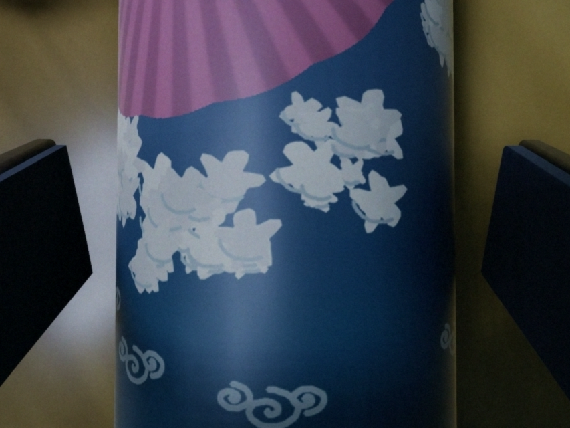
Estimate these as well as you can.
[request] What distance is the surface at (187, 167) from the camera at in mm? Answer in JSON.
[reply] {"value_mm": 65}
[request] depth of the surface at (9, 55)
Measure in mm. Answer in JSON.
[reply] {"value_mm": 131}
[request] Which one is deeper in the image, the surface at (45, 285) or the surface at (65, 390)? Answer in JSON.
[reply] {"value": "surface at (65, 390)"}
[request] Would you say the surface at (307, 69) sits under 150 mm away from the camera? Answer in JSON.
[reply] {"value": true}
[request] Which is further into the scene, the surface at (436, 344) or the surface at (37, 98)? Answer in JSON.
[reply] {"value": "surface at (37, 98)"}
